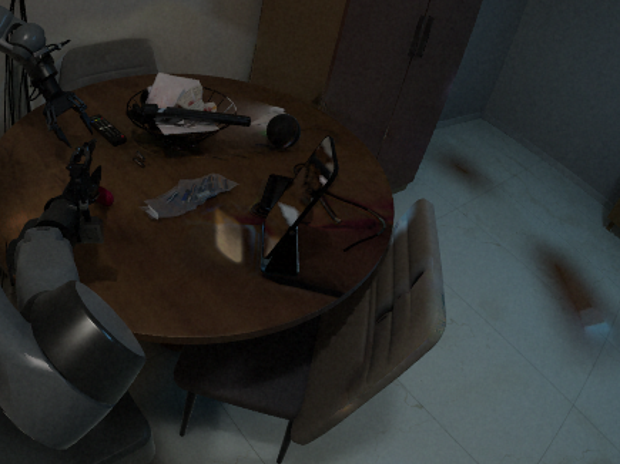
Operator: Is the black framed table mirror at (275, 242) or is the spot at (24, 254) the farther one from the camera?
Robot: black framed table mirror at (275, 242)
Operator: Range to the spot at (324, 353) (mm)? Digits only.
Robot: 1058
Operator: Do you think the spot at (284, 245) or the spot at (94, 53) is closer to the camera?
Robot: spot at (284, 245)
Operator: Out of the spot at (381, 127) and the spot at (318, 372), which is closer in?
Robot: spot at (318, 372)
Operator: Determine whether the spot at (71, 397) is located at a distance greater than 500 millimetres from the camera.
Robot: no
